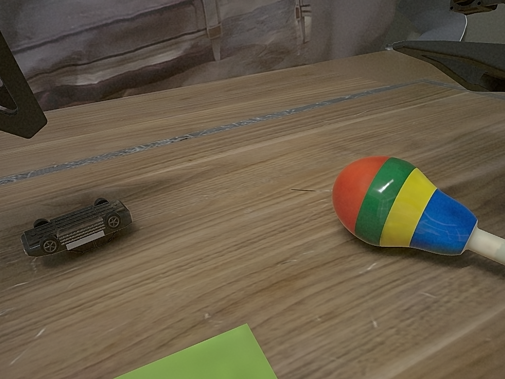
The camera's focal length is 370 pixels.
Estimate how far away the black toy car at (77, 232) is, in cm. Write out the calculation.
Actual size ≈ 3.2 cm
Edge pixels: (70, 212), (84, 252)
Size in pixels = √((84 − 70)² + (252 − 212)²) = 42 px
Depth = focal length × actual size ÷ size in pixels = 370 × 3.2 ÷ 42 = 28.2 cm
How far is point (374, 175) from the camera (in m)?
0.23
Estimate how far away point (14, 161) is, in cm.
43.6
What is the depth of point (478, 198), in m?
0.30
